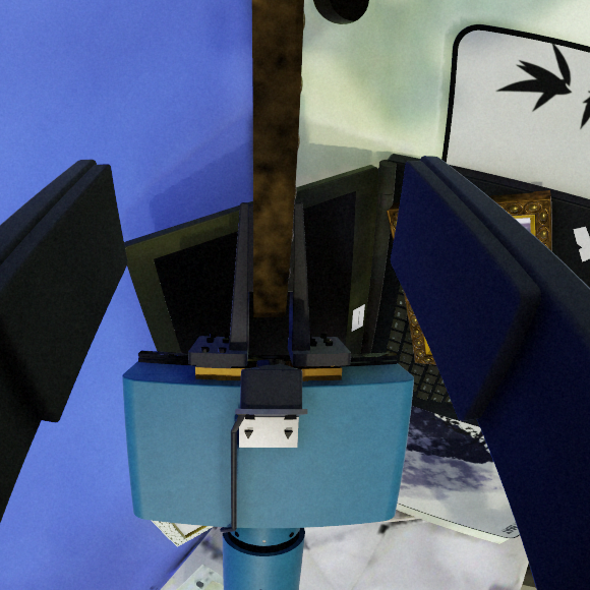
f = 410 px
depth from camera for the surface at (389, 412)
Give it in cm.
19.0 cm

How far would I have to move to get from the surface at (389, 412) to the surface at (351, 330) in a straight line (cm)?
28.0 cm

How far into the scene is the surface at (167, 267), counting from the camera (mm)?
291 mm

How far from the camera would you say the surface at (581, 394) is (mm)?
32 mm

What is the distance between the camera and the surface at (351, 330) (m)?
0.469 m

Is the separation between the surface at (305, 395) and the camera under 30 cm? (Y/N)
Y

